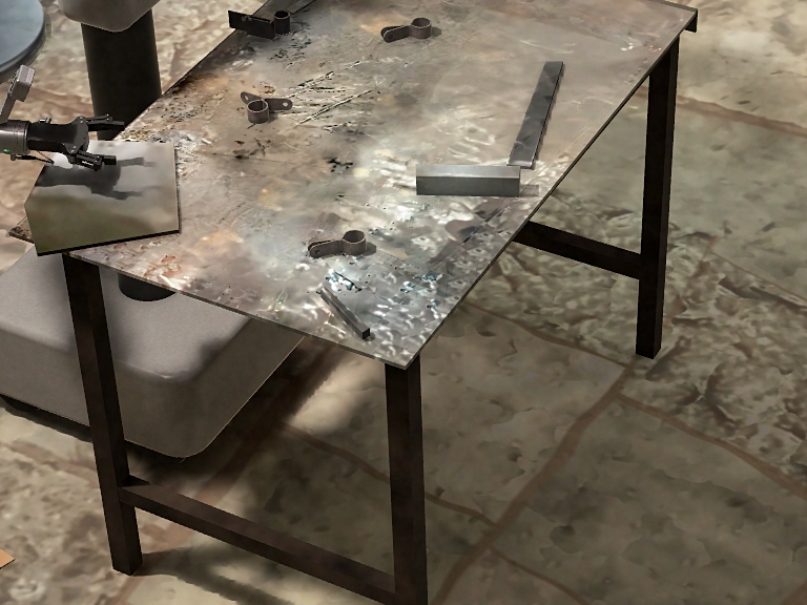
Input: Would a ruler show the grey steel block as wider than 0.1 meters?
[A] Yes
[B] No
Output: [B]
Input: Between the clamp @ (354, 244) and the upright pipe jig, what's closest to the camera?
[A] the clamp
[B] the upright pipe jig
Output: [A]
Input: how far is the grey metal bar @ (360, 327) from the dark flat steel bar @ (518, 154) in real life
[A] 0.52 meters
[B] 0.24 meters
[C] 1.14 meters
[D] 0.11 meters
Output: [A]
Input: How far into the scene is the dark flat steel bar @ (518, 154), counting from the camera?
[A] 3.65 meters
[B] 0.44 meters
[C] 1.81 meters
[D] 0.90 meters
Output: [A]
